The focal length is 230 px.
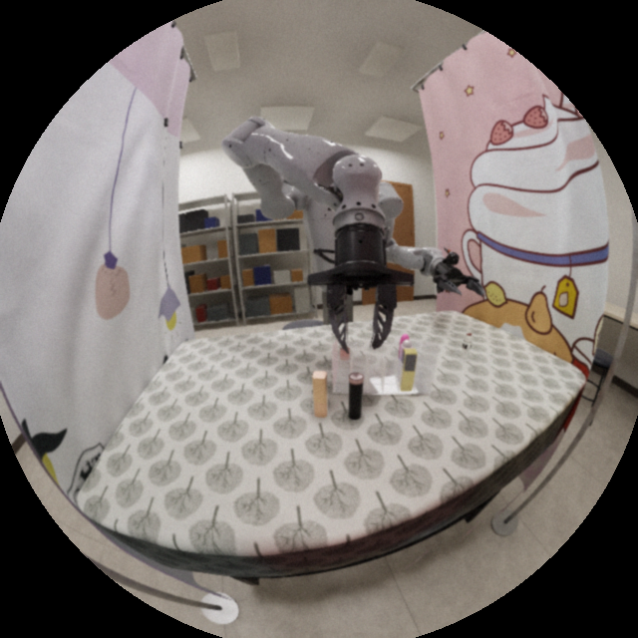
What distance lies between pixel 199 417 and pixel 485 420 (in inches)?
18.25

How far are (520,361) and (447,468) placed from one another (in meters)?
0.397

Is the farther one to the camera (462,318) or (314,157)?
(462,318)

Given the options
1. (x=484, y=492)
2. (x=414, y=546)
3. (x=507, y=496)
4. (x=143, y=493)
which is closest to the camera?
(x=143, y=493)

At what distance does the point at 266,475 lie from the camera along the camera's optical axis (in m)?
0.228

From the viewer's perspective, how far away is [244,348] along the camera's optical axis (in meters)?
0.585

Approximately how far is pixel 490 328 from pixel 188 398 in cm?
85.3

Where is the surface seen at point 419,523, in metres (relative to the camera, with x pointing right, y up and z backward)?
(0.120, -0.245, -0.177)

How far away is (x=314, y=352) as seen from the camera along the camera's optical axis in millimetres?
549

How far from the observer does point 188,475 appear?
0.696ft

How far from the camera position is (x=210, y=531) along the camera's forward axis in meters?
0.138

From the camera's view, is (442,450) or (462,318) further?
(462,318)

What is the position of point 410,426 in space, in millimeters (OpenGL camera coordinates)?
(133, -157, -293)

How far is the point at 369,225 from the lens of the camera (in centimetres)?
29.3

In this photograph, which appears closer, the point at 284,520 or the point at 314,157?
the point at 284,520

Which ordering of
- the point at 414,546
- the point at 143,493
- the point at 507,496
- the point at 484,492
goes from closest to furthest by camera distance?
the point at 143,493 < the point at 484,492 < the point at 414,546 < the point at 507,496

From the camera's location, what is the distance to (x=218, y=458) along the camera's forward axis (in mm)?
247

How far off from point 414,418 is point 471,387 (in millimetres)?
151

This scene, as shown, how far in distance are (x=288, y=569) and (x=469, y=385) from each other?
1.417ft

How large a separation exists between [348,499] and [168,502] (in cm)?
20.4

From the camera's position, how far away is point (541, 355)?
1.317 ft

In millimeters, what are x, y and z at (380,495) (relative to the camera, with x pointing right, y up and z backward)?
(67, -193, -192)

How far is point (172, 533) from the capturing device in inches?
4.88
